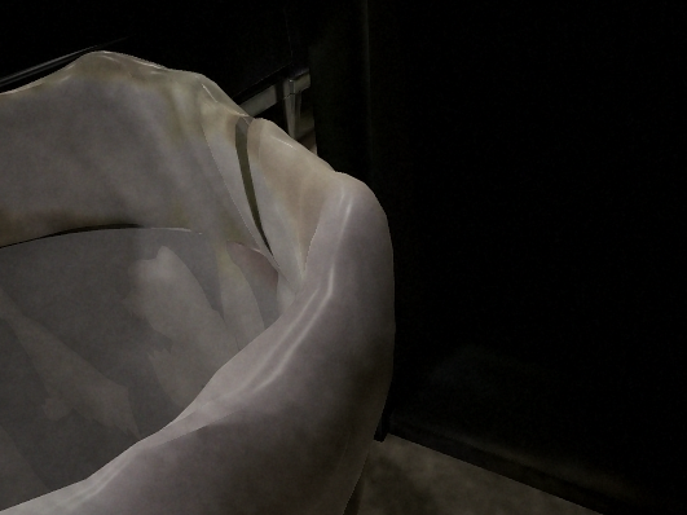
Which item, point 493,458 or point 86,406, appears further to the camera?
point 493,458

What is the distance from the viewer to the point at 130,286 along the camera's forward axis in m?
0.249

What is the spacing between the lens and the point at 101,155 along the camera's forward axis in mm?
210

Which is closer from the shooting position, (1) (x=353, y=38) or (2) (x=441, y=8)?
(1) (x=353, y=38)

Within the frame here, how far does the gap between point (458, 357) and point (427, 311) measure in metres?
0.054

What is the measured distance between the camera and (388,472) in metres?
0.440

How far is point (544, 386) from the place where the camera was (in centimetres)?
47.2

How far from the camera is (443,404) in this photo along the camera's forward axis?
18.24 inches

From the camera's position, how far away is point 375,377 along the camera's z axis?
9.5 centimetres

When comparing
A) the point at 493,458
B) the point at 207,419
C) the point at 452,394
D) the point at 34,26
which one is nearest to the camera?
the point at 207,419

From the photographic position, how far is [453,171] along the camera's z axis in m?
0.470

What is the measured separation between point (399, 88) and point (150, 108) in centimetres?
17.4

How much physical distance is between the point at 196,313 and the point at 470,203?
0.363 metres

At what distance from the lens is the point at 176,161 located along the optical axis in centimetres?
20.5

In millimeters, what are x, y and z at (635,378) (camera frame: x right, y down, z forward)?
(252, 104, 472)

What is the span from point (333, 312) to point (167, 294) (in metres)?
0.178

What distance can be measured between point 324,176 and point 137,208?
13.8cm

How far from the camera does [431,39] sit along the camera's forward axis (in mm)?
359

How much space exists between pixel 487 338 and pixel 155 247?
368 mm

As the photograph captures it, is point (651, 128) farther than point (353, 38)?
Yes

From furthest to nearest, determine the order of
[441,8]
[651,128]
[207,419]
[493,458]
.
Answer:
[651,128], [493,458], [441,8], [207,419]

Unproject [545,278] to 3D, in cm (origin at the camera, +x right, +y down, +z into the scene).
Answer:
(21.7, 2.3, 59.4)

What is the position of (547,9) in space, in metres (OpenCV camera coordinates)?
(0.248, -0.301, 0.676)
